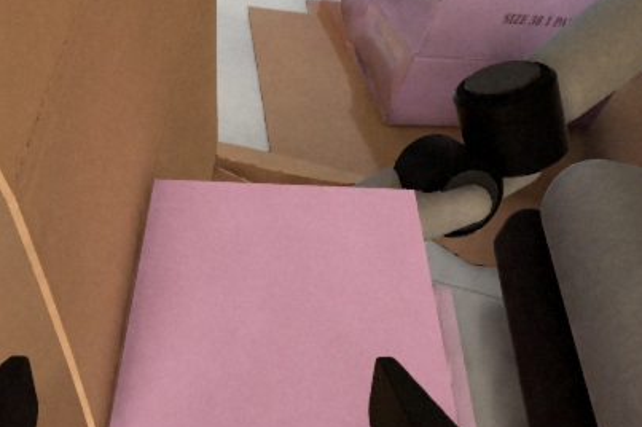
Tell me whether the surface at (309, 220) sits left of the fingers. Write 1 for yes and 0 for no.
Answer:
0
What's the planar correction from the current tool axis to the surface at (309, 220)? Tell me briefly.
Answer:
Move 34 mm right and 46 mm down.
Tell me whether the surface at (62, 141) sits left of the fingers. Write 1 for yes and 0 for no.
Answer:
1
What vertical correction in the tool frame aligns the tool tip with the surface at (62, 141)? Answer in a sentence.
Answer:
In the wrist camera image, the vertical offset of the surface at (62, 141) from the gripper's pointing line is 22 mm up.
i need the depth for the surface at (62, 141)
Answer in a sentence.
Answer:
Seen from the camera, the surface at (62, 141) lies at a depth of 150 mm.
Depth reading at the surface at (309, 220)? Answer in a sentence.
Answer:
Measured from the camera, the surface at (309, 220) is 240 mm away.
